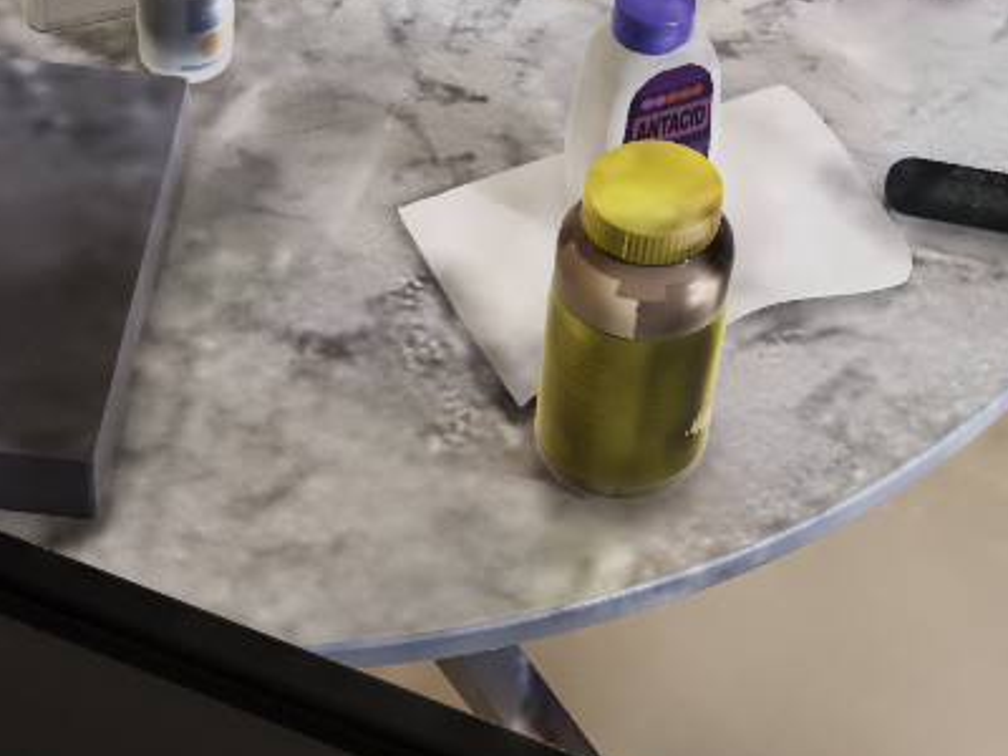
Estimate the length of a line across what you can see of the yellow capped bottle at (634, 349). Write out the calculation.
Real size ~ 7.7 cm
Edge pixels: (544, 337), (717, 361)
Size in the image = sqrt((717 - 544)**2 + (361 - 337)**2) = 175 px
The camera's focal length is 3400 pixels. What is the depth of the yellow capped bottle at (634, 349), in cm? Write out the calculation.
Depth = focal length * real size / size in the image = 3400 * 7.7 / 175 = 149.6 cm
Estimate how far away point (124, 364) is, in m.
1.547
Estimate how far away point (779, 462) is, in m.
1.560
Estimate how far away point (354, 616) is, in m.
1.474
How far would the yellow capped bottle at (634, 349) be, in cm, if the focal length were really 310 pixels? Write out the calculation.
Depth = focal length * real size / size in the image = 310 * 7.7 / 175 = 13.6 cm
